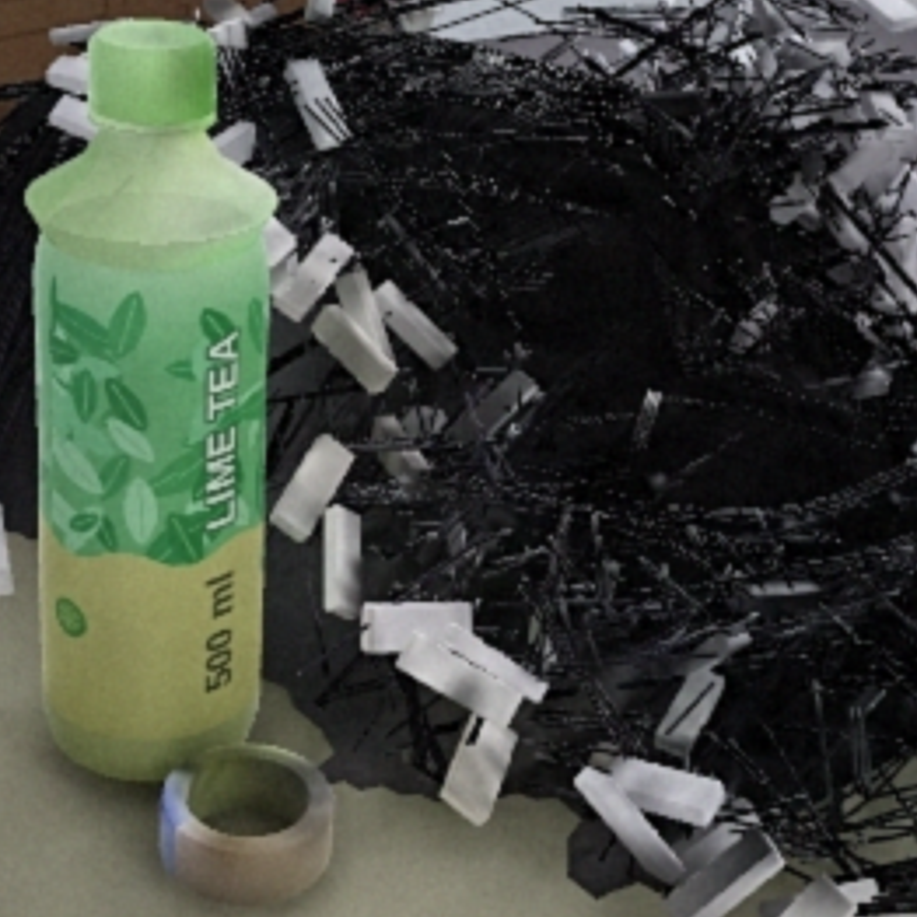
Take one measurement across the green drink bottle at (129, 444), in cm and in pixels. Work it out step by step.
True size ≈ 6.1 cm
Endpoints: (38, 442), (265, 448)
Apparent size = √((265 - 38)² + (448 - 442)²) = 227 px
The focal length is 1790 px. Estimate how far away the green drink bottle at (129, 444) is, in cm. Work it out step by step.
Distance = focal length · true size / apparent size = 1790 · 6.1 / 227 = 48.1 cm
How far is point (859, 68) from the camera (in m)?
0.70
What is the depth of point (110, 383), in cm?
45.3
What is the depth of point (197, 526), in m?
0.47
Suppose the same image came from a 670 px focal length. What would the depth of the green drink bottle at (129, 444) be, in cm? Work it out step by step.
Distance = focal length · true size / apparent size = 670 · 6.1 / 227 = 18.0 cm
